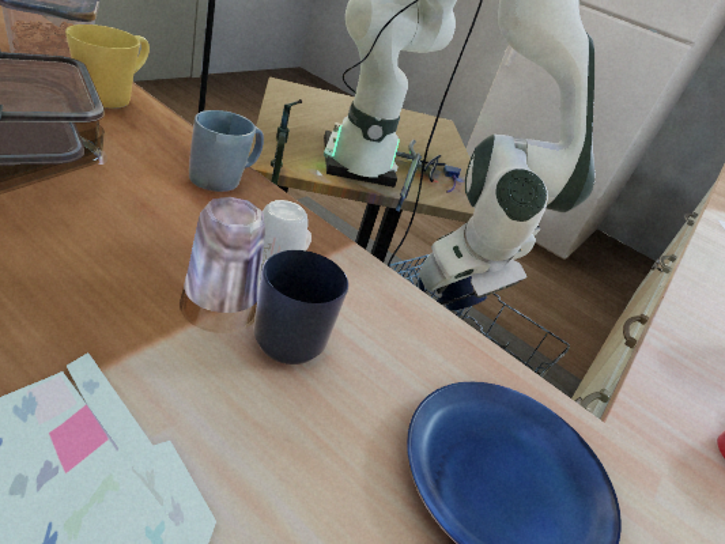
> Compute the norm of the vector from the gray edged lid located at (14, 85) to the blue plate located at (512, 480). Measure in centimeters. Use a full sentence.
The real-world distance between the gray edged lid located at (14, 85) and the blue plate located at (512, 480) is approximately 78.6 centimetres.
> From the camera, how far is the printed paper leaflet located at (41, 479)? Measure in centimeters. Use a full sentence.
The printed paper leaflet located at (41, 479) lies at roughly 40.0 centimetres from the camera.
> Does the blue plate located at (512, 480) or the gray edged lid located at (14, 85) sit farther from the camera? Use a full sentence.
Out of the blue plate located at (512, 480) and the gray edged lid located at (14, 85), the one further from the camera is the gray edged lid.
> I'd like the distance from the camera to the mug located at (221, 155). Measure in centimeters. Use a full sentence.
The picture puts the mug located at (221, 155) at a depth of 75.1 centimetres.
